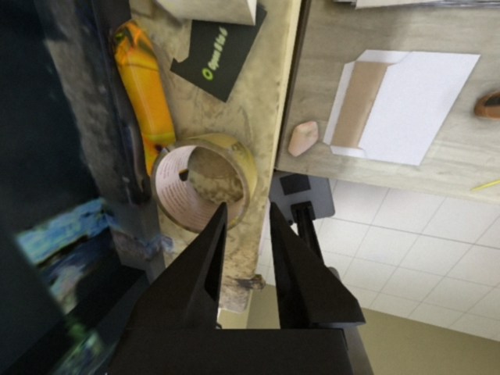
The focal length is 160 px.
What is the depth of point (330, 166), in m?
0.518
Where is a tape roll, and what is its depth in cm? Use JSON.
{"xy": [164, 169], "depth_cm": 14.0}
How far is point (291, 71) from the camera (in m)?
0.465
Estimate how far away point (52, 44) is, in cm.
12.8
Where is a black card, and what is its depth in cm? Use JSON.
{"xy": [227, 48], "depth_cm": 13.2}
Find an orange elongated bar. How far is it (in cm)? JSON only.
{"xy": [141, 73], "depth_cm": 12.7}
